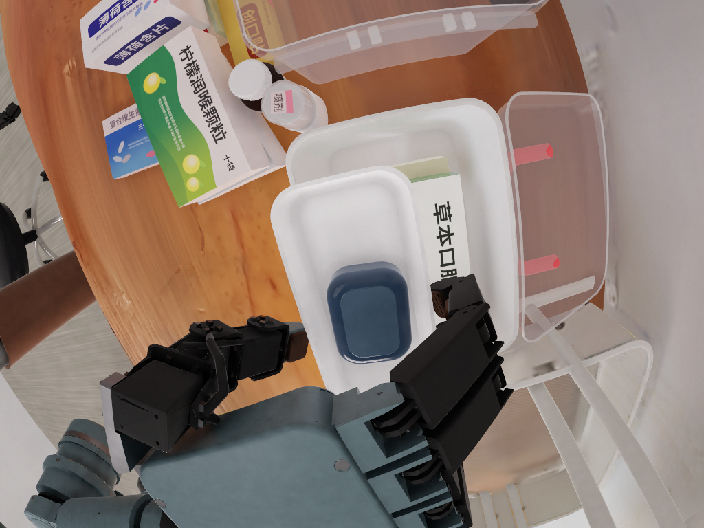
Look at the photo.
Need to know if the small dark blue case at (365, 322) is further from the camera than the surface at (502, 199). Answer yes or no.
no
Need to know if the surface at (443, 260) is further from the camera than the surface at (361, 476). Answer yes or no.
yes
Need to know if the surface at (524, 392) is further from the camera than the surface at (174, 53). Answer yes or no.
yes
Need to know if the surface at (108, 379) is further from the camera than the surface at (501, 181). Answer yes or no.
no
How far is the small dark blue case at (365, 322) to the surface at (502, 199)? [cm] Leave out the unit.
15
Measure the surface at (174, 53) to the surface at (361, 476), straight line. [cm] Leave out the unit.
31
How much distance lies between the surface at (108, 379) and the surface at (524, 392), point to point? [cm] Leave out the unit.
44
